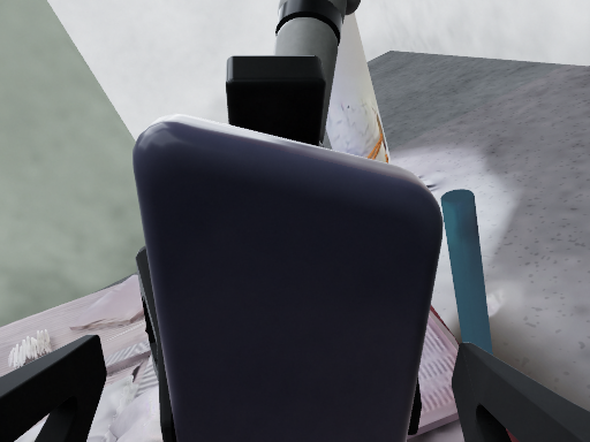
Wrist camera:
So how far away from us is the surface at 13,429 in this picture? A rough figure will do.
Around 0.08 m.

What is the distance between the camera and the dark blue power bank at 318,340? A rough figure will do.
Around 0.12 m.

Does the camera see the surface at 243,387 at a greater distance than the surface at 422,427?
No.

How far back from the lens is the surface at 143,433? A rough figure will do.
Around 0.40 m.

Need depth of the surface at 512,410 from the camera. A rough figure will do.
Around 0.08 m.

Estimate how far from the lens the surface at 145,352 is. A rough figure will do.
Around 0.60 m.

Is the surface at 289,439 nearer than 0.26 m to the camera or not?
Yes.

